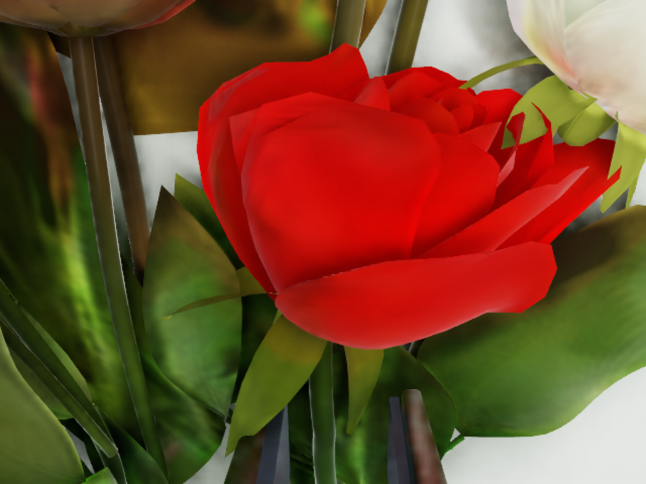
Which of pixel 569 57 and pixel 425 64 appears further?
pixel 425 64

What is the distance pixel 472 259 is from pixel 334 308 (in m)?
0.02

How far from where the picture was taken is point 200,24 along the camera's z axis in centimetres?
12.8

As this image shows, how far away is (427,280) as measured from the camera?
0.303ft

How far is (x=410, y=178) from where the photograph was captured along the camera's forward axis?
8.6 centimetres

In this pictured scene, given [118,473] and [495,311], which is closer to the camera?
[495,311]

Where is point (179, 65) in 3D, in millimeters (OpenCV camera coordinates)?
(-30, -37, 132)

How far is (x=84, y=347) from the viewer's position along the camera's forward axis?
0.494 feet

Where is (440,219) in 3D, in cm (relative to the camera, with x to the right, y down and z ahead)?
(2.0, -0.4, 10.2)

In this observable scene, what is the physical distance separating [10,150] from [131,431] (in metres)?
0.07

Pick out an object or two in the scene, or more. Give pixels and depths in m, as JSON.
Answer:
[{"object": "red rose", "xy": [303, 222], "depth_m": 0.092}]

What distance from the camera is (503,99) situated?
0.394 feet

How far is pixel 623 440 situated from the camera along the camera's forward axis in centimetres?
16.8

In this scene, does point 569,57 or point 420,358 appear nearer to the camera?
point 569,57

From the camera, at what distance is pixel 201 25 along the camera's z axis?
0.419 feet

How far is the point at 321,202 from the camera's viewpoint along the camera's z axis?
0.292 feet

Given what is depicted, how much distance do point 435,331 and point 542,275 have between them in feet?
0.07

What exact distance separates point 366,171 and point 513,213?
3.0 cm
